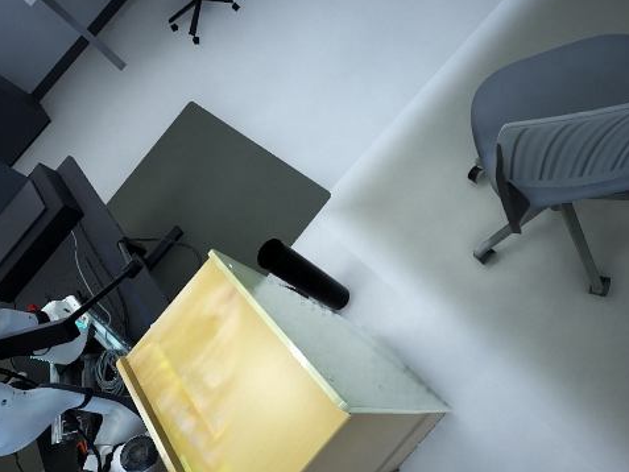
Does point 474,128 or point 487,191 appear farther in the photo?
point 487,191

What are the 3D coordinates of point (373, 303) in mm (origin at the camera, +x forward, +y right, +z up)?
(1635, 242, -278)

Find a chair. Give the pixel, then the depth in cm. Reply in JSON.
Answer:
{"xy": [537, 116], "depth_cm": 107.3}

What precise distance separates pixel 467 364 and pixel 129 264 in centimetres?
115.3

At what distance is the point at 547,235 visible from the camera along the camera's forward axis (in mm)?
1457

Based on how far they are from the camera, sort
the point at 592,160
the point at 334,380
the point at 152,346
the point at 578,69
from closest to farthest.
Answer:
1. the point at 334,380
2. the point at 152,346
3. the point at 592,160
4. the point at 578,69

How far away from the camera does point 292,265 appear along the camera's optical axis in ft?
4.493

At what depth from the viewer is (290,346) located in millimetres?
595

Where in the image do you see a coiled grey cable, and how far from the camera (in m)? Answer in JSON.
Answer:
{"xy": [103, 383], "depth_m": 1.110}

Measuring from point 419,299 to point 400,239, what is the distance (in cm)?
27.3

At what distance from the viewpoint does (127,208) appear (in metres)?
2.554

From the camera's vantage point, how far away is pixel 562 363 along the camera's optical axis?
129.7 cm

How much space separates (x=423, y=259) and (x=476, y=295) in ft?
0.801

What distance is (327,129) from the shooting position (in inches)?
82.13

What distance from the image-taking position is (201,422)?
63.8cm

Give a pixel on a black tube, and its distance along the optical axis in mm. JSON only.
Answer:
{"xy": [338, 297], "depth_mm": 1613}

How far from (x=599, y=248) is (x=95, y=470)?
62.32 inches

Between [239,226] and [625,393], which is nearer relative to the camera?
[625,393]

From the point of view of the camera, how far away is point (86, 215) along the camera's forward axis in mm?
1517

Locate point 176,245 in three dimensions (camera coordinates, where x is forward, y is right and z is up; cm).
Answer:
(224.2, -78.1, -5.6)
